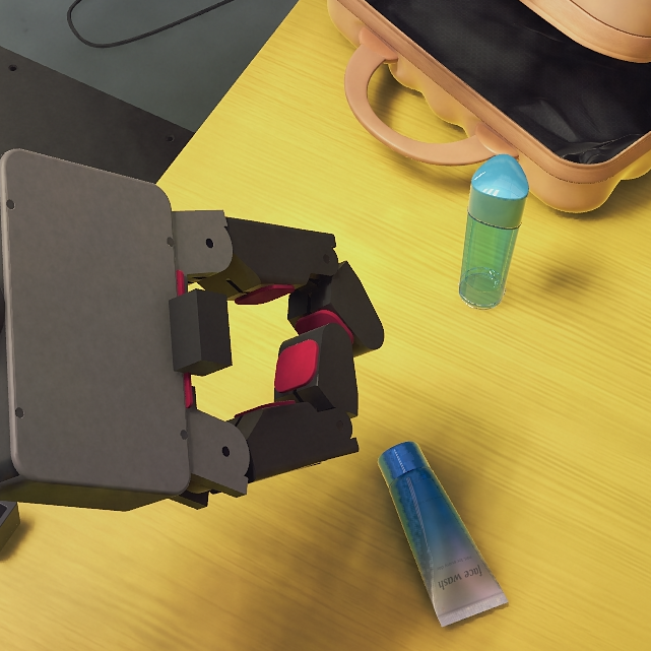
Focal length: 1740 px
- hey which is further back, the blue green bottle @ (483,279) or the spot at pixel (283,4)
= spot at pixel (283,4)
- hey which is further back, the spot at pixel (605,476) or the spot at pixel (264,109)
= spot at pixel (264,109)
- hey which is further back, the spot at pixel (182,321) or the spot at pixel (434,377)
= spot at pixel (434,377)
- Any idea how far the spot at pixel (281,212) is from the blue green bottle @ (483,279)? (in m) Just the number.
= 0.18
- Determine whether the spot at pixel (51,512) is positioned at a distance of less than 0.52 metres from the camera. Write 1 for yes and 0 for no.
= 0
- Please report the distance between the lens and the spot at pixel (281,212). (in m) Just the number.
= 1.35
